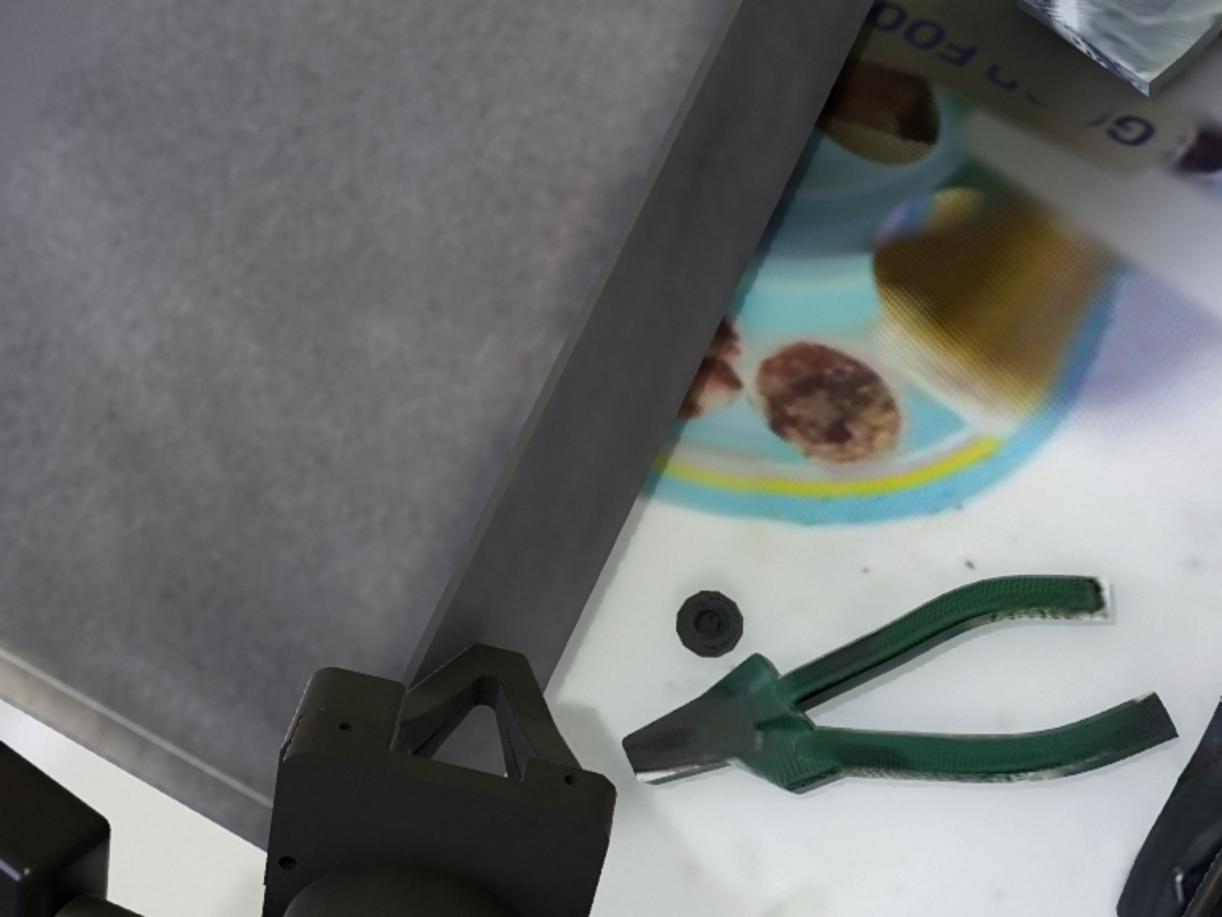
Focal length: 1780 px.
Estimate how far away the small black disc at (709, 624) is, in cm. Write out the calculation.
Physical size ≈ 1.9 cm
Endpoints: (676, 624), (743, 624)
Apparent size = 743 - 676 = 67 px
Distance from the camera = focal length × physical size / apparent size = 1780 × 1.9 / 67 = 50.5 cm
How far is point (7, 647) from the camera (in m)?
0.464
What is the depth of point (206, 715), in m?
0.441
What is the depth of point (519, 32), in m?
0.462
